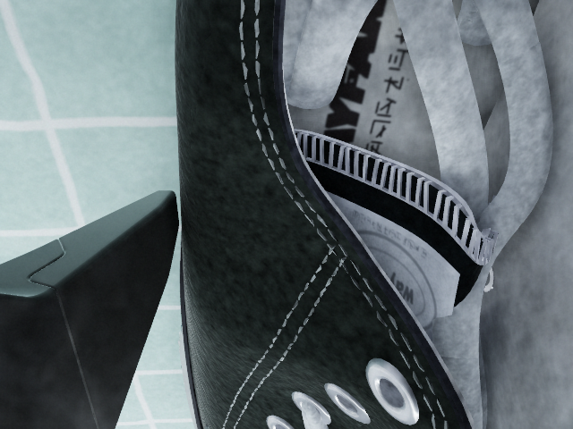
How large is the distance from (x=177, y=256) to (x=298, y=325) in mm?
83

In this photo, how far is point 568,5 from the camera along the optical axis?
7.8 centimetres

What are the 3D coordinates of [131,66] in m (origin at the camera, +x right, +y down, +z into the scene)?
(-0.044, -0.042, 0.123)

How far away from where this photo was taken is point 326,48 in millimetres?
78

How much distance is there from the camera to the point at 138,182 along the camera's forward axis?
0.144 m

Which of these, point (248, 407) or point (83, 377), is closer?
point (83, 377)

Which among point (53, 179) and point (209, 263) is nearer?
point (209, 263)

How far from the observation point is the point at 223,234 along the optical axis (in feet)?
0.308

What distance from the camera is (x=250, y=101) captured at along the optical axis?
6.7 cm

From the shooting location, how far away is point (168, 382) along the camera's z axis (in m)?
0.201

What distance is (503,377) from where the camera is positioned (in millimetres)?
89

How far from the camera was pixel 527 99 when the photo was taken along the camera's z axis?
7.8 cm

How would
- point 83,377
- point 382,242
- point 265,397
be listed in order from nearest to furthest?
1. point 83,377
2. point 382,242
3. point 265,397

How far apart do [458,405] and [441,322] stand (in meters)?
0.021

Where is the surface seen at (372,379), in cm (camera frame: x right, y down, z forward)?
(1.5, 3.0, 7.9)

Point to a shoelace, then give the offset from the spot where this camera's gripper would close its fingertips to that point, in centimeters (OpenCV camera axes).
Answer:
(517,64), offset (3.1, -2.5, -3.6)

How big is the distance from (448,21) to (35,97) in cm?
11.5

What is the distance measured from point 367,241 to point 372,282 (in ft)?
0.055
